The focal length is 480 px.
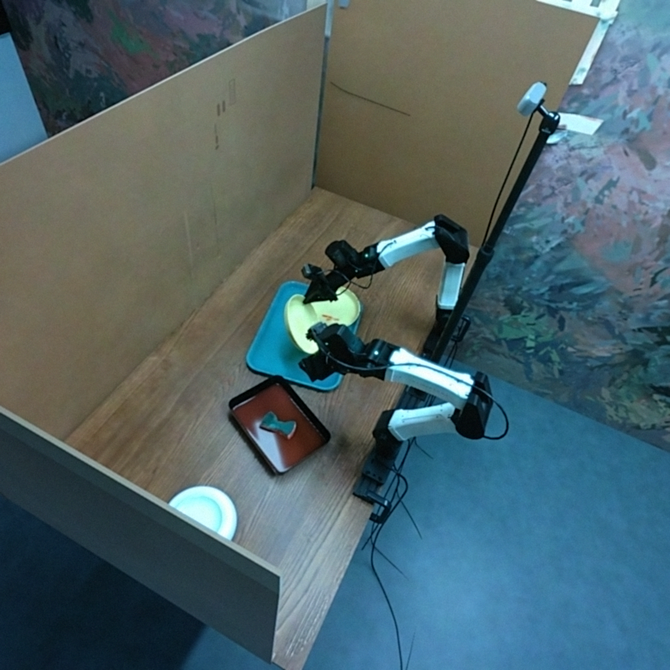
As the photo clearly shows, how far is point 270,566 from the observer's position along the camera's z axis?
1.423ft

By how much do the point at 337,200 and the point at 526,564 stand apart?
5.574 ft

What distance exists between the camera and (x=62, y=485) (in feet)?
2.197

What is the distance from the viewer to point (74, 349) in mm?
1170

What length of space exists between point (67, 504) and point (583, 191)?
1.778 meters

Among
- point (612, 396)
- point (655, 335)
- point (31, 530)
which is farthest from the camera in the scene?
point (612, 396)

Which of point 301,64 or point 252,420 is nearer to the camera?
point 252,420

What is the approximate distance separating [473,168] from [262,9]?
3.172 ft

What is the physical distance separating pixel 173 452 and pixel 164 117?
2.760 ft

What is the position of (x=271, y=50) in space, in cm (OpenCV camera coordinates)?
(-18.4, -82.7, 139.7)

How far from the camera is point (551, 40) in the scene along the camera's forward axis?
1425mm

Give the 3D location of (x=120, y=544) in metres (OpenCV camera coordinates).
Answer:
(-0.366, 0.356, 0.817)

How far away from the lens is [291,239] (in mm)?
1903

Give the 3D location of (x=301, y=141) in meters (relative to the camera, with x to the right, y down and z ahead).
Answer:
(-0.126, -0.727, 1.799)

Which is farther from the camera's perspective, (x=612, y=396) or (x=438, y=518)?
(x=612, y=396)

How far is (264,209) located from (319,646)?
5.141 feet

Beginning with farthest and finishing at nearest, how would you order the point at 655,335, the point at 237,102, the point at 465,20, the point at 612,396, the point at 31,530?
the point at 612,396 > the point at 655,335 > the point at 31,530 > the point at 465,20 > the point at 237,102

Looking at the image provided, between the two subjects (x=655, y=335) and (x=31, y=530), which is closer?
(x=31, y=530)

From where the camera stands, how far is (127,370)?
4.636ft

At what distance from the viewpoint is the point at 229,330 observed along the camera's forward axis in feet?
5.170

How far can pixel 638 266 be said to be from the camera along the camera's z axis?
1.787 metres

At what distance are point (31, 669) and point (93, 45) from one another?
8.163ft

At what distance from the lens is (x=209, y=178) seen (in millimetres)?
1385
